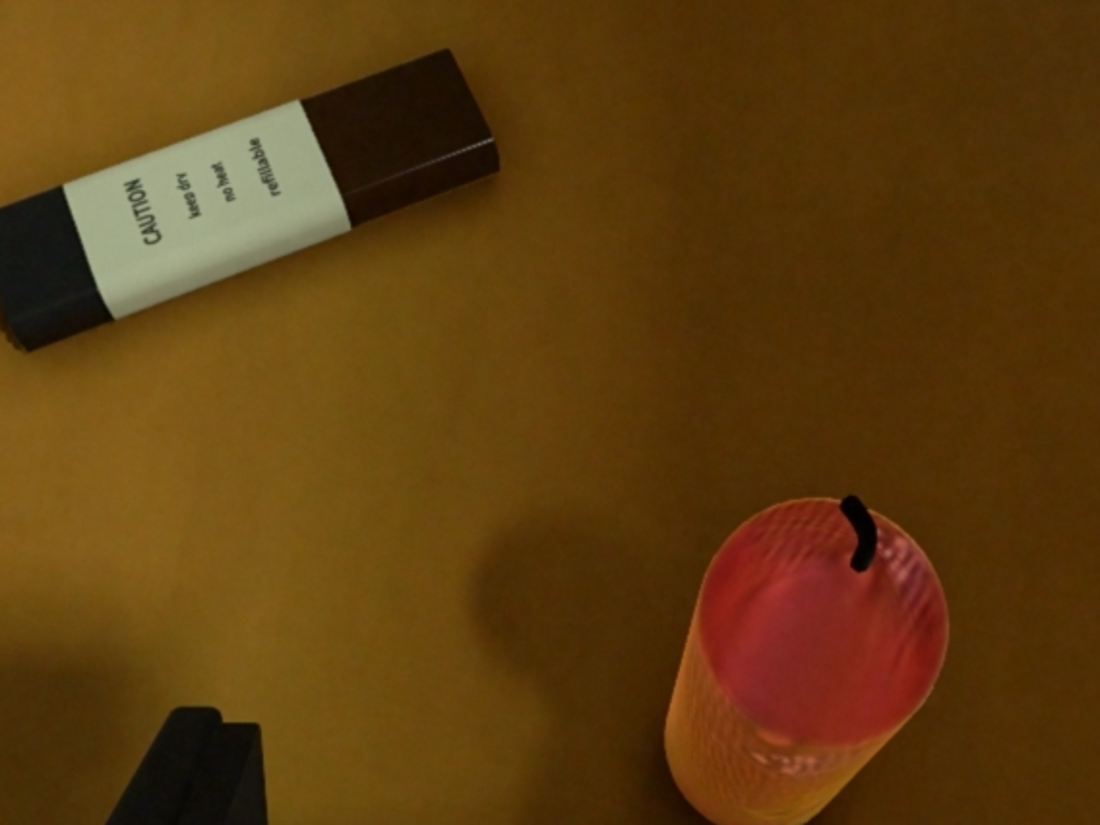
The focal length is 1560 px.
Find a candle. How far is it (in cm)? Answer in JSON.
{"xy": [781, 672], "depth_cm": 15.4}
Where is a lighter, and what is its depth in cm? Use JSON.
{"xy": [295, 165], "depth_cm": 25.5}
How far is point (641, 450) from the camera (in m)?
0.245
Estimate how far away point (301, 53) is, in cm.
27.8
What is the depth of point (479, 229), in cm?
26.2
